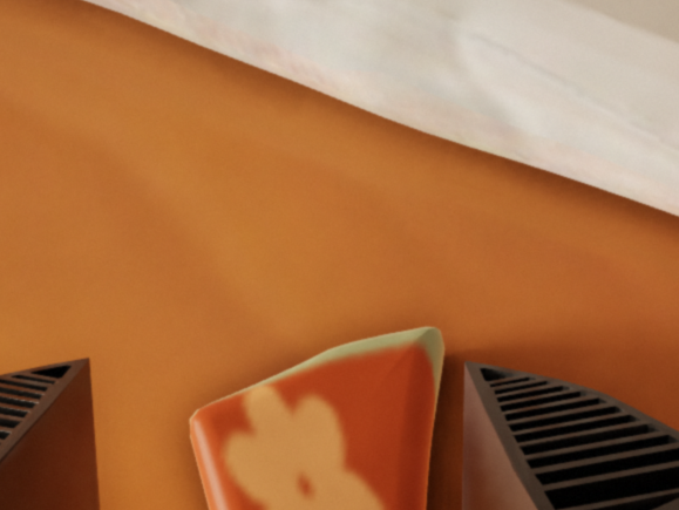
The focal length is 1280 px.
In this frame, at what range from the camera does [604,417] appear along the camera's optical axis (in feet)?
0.455

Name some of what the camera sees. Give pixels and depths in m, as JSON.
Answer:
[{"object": "small orange-red block", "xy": [357, 482], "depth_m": 0.180}]

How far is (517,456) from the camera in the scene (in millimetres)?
128

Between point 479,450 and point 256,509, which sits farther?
point 256,509

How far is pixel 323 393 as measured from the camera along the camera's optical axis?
186 millimetres

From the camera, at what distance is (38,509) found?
13.8 cm

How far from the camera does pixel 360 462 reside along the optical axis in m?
0.181

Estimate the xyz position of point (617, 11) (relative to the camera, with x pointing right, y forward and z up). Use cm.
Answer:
(4.6, 21.4, 4.1)

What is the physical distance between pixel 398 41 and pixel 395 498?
2.93 inches

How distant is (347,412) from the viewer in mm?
185

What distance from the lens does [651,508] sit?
117mm

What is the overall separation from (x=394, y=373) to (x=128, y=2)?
3.25 inches

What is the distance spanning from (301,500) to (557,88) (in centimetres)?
7.8

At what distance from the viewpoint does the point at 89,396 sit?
0.525 feet

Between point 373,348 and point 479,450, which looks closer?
point 479,450

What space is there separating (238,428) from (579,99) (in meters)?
0.076

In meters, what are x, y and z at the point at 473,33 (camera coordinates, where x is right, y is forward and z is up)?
(0.022, 0.209, 0.036)
